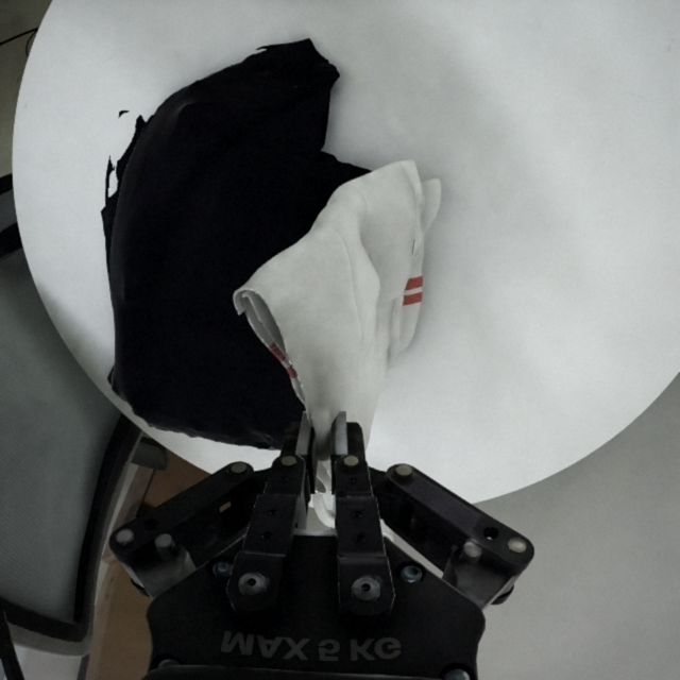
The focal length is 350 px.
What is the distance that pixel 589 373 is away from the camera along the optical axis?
35.8 cm

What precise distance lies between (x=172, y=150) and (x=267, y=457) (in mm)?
382

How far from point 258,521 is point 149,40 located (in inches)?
12.96

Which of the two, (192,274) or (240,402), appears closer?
(192,274)

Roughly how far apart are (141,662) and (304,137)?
1225 mm

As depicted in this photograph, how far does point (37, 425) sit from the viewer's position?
11.02 inches

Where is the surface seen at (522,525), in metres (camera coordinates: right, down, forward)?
(0.427, 0.434, 0.662)

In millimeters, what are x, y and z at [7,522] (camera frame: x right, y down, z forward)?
(-312, 171, 188)

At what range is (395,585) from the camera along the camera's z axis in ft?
0.240

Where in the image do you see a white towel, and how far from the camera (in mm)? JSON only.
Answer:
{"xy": [317, 333], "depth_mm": 141}

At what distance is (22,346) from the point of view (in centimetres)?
29.1

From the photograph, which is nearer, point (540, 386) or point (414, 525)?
point (414, 525)

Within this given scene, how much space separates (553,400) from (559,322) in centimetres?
12.0

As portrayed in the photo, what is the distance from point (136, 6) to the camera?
154mm

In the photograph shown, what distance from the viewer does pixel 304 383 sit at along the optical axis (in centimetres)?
13.8

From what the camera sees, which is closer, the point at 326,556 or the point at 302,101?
the point at 326,556

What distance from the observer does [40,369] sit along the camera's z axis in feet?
1.033

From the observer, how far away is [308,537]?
90 millimetres
